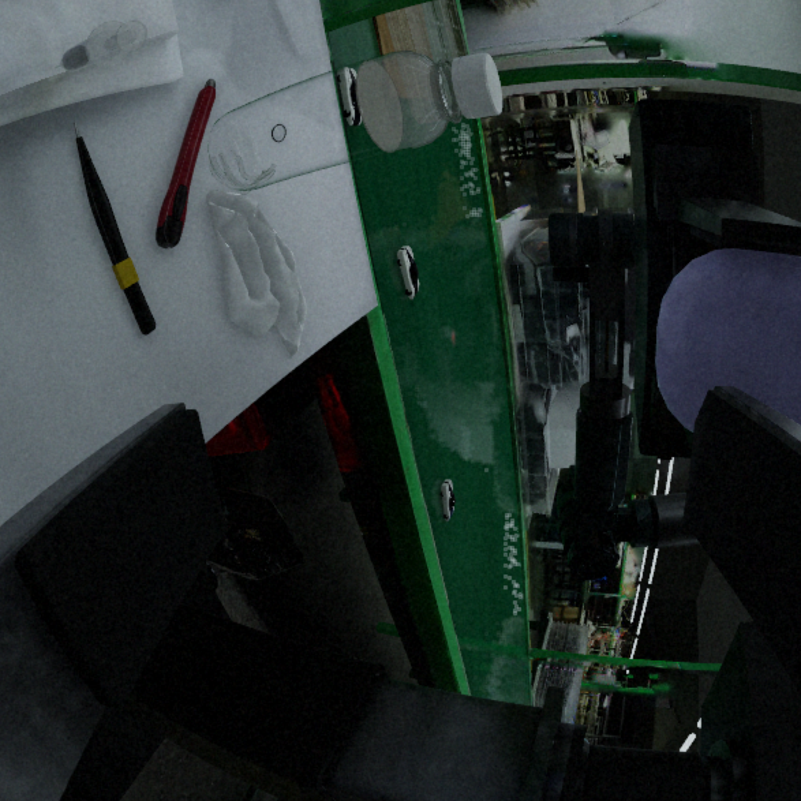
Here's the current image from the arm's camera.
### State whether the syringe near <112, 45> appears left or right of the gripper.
Left!

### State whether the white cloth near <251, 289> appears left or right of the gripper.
Left!

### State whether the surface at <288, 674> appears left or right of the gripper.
Left!

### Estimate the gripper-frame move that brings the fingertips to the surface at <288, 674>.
Left 14.7 cm / down 32.9 cm / forward 21.4 cm

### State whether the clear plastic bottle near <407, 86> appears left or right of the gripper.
Left!

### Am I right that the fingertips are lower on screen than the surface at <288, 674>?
No

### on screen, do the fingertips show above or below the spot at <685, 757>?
Above

